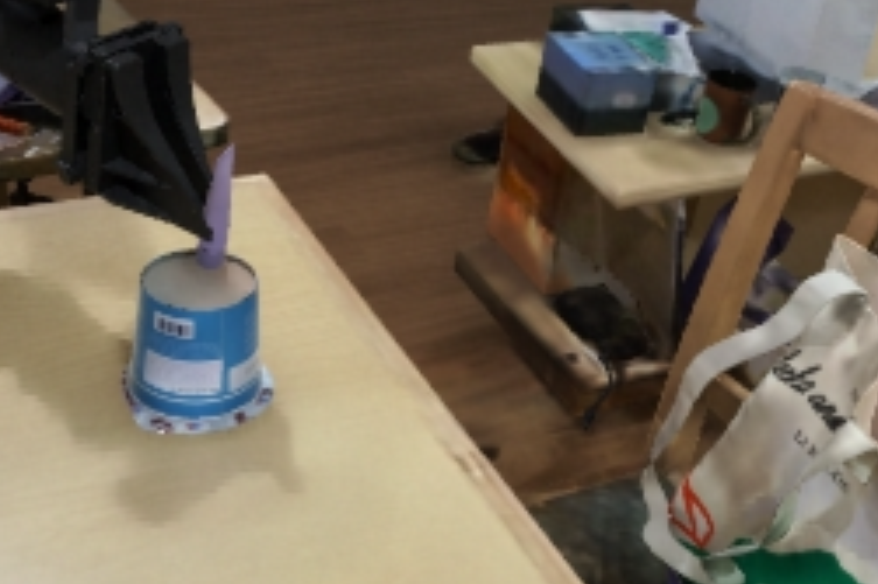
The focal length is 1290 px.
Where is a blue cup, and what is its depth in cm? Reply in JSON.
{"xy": [218, 389], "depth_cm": 81.2}
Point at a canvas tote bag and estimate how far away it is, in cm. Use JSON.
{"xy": [876, 557], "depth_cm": 94.8}
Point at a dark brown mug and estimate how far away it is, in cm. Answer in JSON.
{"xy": [729, 103], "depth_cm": 195.5}
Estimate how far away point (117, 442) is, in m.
0.800
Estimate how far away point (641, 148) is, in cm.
195.6
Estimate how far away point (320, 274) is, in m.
0.986
